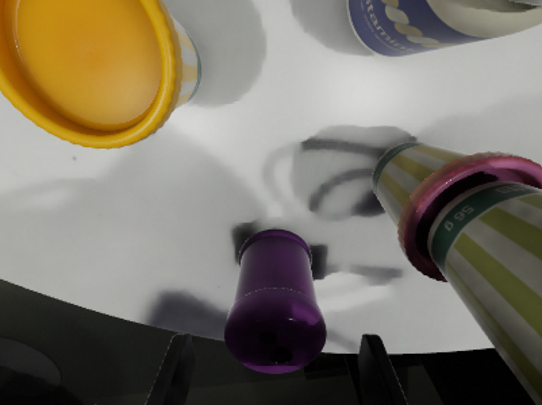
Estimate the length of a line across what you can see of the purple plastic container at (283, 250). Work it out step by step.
True size ≈ 3.9 cm
Opposite edges: (239, 267), (310, 266)
Apparent size = √((310 − 239)² + (267 − 266)²) = 71 px
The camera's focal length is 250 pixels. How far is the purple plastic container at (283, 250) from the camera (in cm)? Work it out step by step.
Depth = focal length × true size / apparent size = 250 × 3.9 / 71 = 13.7 cm
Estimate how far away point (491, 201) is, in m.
0.069
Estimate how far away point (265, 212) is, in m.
0.147
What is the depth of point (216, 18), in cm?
10.7
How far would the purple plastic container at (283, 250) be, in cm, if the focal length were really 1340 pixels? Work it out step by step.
Depth = focal length × true size / apparent size = 1340 × 3.9 / 71 = 73.6 cm
